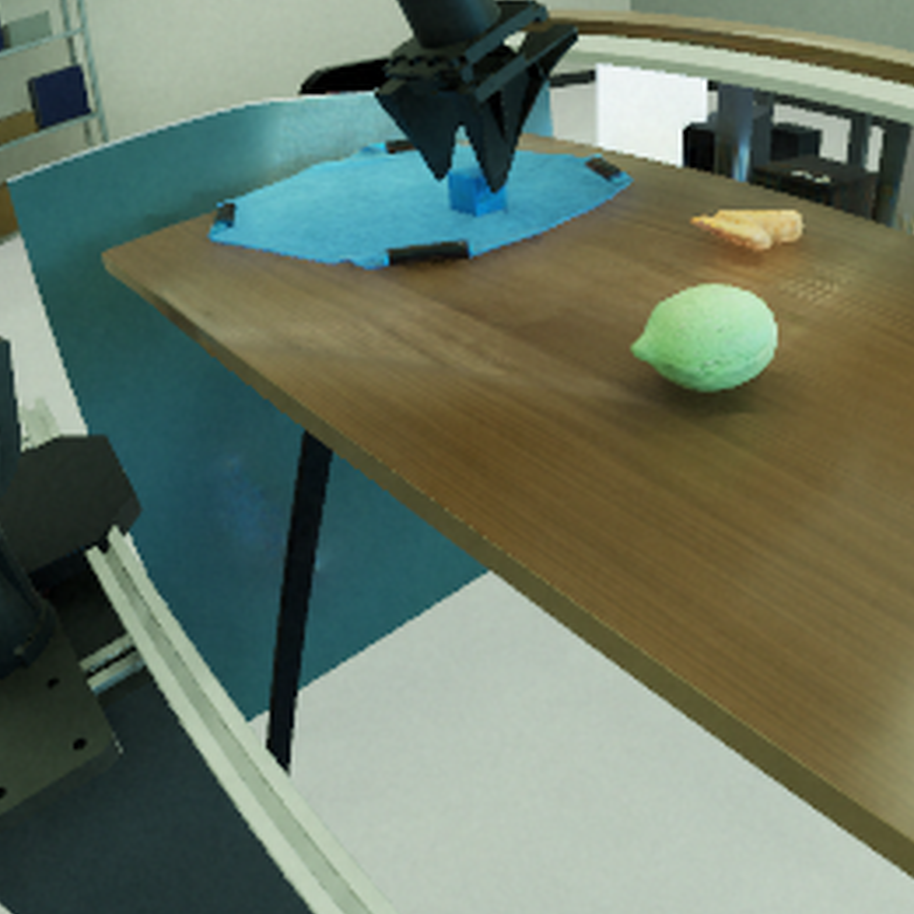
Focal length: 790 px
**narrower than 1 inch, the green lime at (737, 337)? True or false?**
false

